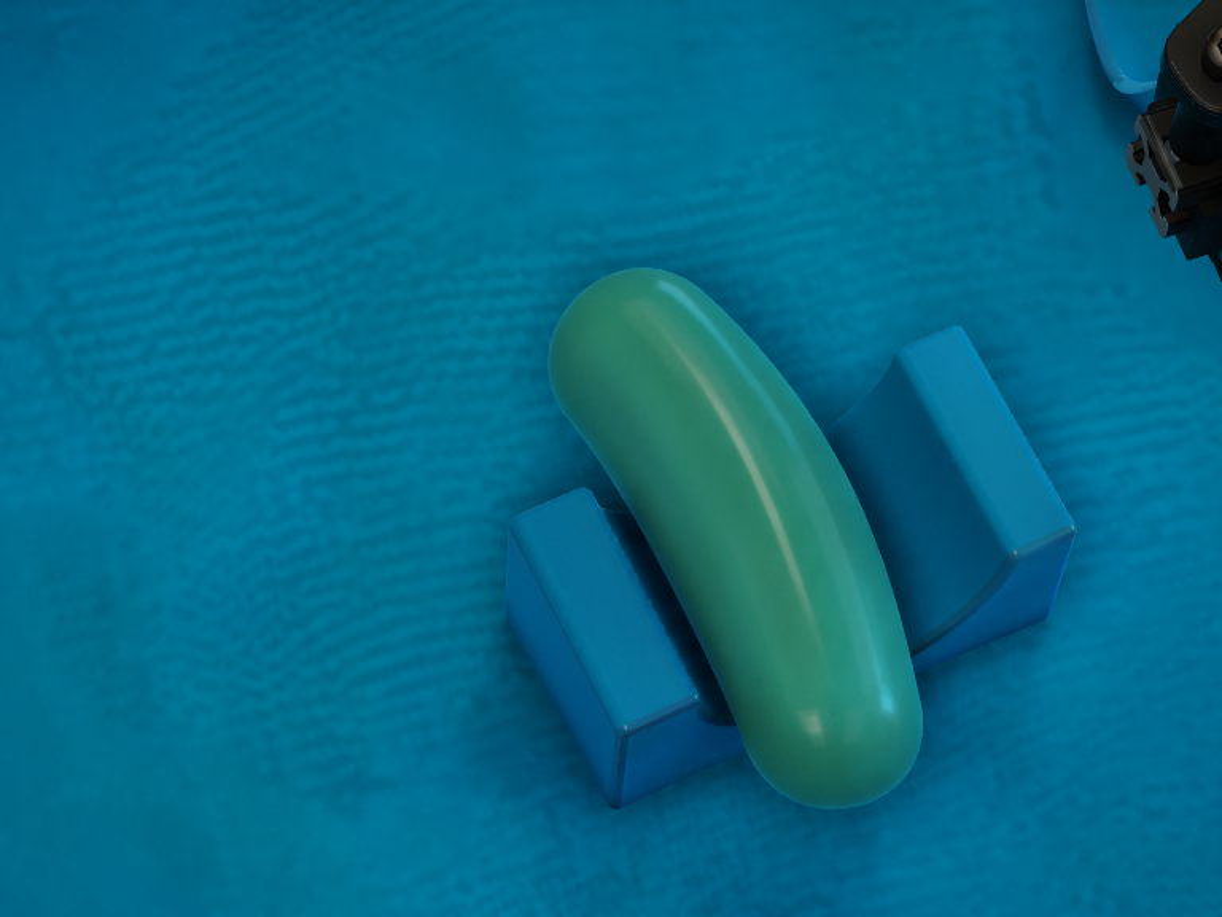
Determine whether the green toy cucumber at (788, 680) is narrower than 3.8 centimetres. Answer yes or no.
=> Yes.
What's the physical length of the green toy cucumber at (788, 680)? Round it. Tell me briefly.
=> A ruler laid along the green toy cucumber at (788, 680) would read about 7 centimetres.
